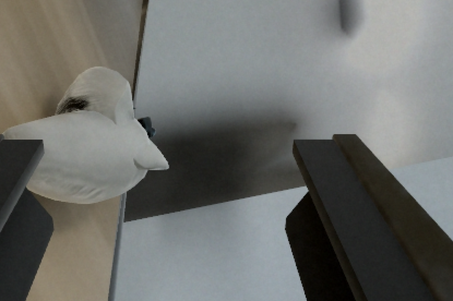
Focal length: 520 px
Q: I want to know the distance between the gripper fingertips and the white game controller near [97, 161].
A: 0.124 m.
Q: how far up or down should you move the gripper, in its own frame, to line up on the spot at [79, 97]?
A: 0.039 m down.
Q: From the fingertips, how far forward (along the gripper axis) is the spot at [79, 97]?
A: 0.158 m.
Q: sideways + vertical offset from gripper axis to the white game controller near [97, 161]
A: 0.034 m left, 0.050 m down.
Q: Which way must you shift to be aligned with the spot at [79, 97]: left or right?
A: Left.
